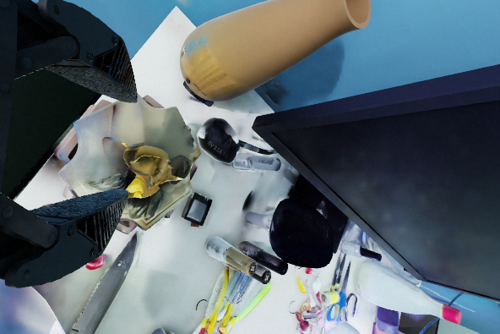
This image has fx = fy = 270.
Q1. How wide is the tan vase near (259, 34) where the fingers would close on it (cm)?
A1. 7.2

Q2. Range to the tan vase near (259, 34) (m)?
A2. 0.256

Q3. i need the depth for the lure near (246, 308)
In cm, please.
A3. 42.8

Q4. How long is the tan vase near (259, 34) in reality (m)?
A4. 0.216

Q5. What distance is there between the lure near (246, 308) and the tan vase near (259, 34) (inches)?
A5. 16.2

